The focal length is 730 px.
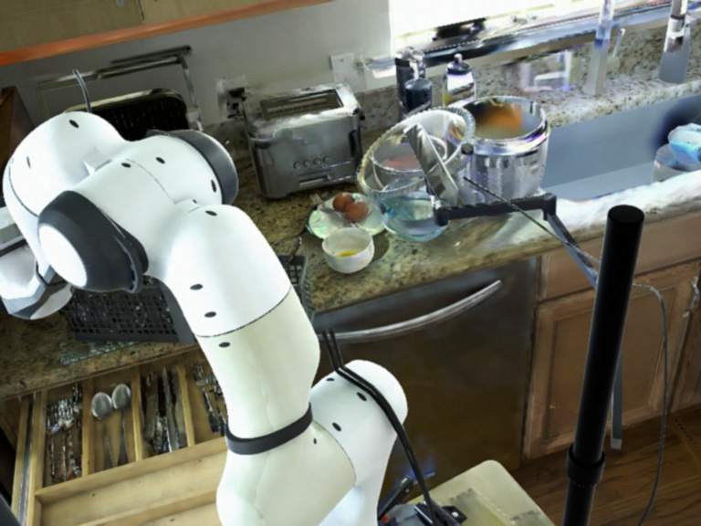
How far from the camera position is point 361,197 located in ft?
5.60

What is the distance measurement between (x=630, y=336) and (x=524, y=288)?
40.7 centimetres

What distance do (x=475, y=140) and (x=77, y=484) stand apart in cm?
100.3

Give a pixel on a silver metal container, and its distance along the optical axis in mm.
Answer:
[514, 112], 1643 mm

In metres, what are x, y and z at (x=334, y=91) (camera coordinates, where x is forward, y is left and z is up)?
(1.824, 0.040, 0.426)

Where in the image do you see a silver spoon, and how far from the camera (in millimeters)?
[105,404], 1442 millimeters

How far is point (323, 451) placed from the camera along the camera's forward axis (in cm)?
75.6

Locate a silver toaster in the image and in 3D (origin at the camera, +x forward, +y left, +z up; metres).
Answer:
(323, 122), at (1.665, 0.061, 0.318)

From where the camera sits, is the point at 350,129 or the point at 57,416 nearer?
the point at 57,416

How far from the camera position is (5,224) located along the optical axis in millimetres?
1000

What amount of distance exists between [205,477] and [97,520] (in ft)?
0.62

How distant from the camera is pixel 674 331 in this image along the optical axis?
1898 millimetres

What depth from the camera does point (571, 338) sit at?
5.942 feet

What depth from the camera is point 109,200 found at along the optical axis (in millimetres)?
691

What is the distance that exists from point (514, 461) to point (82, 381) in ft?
3.87

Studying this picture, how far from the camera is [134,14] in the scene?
136.4 cm

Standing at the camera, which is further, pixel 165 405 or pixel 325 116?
pixel 325 116

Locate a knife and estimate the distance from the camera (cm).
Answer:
[151, 422], 137.6 cm

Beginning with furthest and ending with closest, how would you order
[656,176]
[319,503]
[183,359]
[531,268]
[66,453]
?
[656,176]
[531,268]
[183,359]
[66,453]
[319,503]

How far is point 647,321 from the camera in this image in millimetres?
1859

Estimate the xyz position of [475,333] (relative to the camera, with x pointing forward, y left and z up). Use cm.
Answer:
(169.7, -28.9, -16.4)
